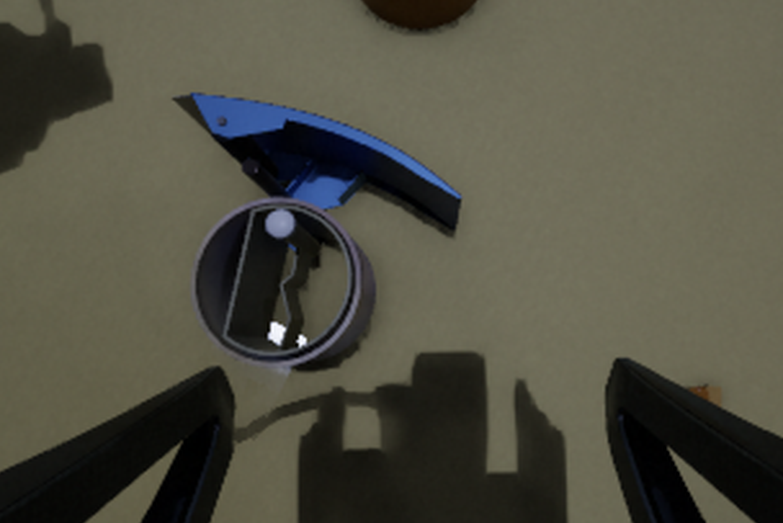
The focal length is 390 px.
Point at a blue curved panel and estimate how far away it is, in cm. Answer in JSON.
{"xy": [284, 145], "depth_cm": 23.5}
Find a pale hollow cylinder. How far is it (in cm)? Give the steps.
Position in the image: (215, 289)
Edge pixels: (191, 283), (376, 283)
Size in pixels = 376 - 191 = 185 px
Actual size ≈ 8.8 cm
Depth = focal length × actual size / size in pixels = 390 × 8.8 / 185 = 18.6 cm
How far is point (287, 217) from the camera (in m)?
0.19
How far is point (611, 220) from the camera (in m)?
0.24
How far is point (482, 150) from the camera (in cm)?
24.6
